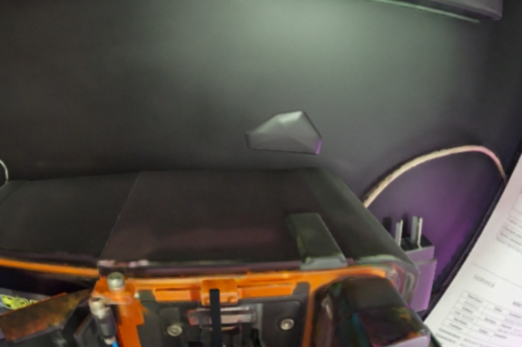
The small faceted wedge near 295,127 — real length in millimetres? 35
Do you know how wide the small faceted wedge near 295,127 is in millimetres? 21
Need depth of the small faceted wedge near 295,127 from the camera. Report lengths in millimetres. 183
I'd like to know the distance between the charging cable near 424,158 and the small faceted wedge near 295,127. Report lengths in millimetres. 77
